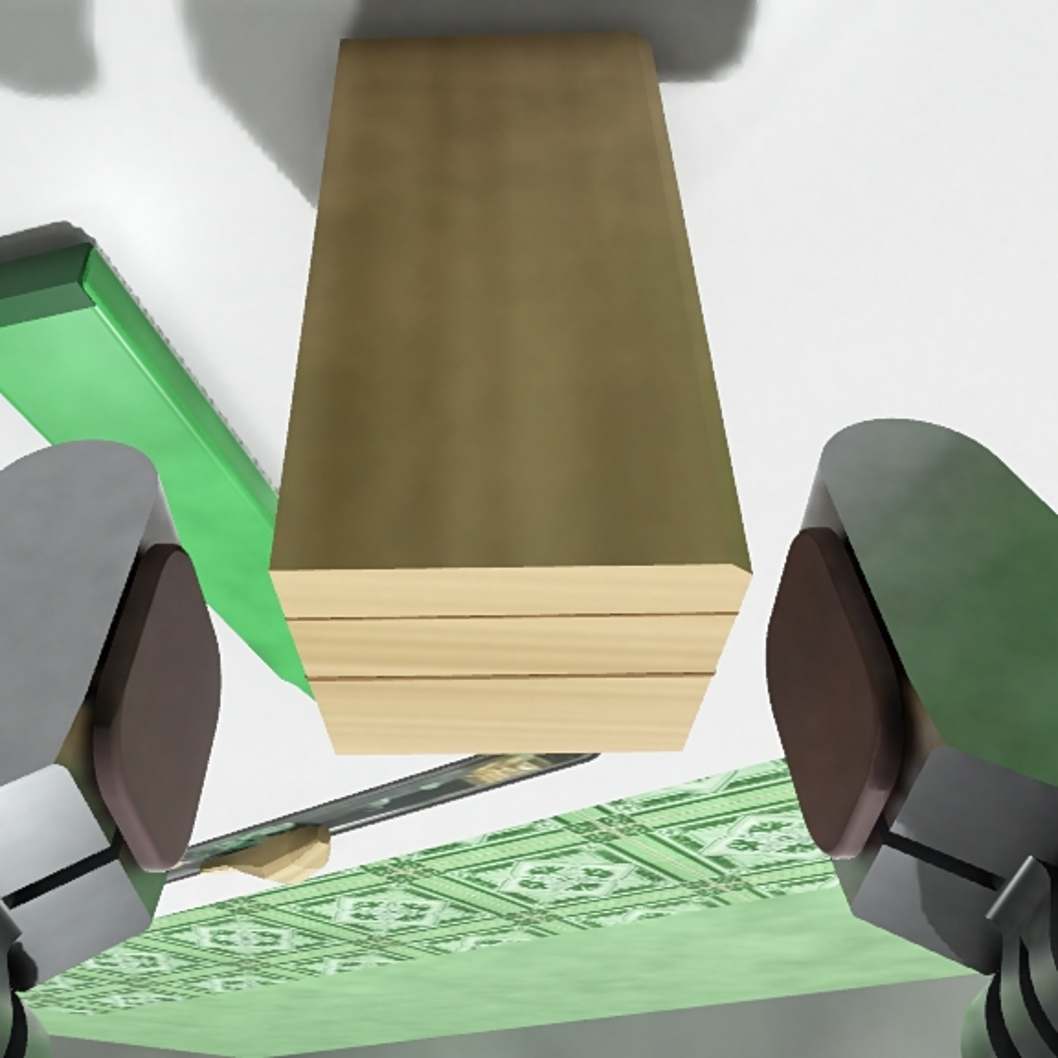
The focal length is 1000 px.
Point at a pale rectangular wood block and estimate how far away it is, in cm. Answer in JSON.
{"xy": [574, 528], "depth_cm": 9.8}
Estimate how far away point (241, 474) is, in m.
0.226
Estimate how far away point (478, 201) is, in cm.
12.7
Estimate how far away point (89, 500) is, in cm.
11.2
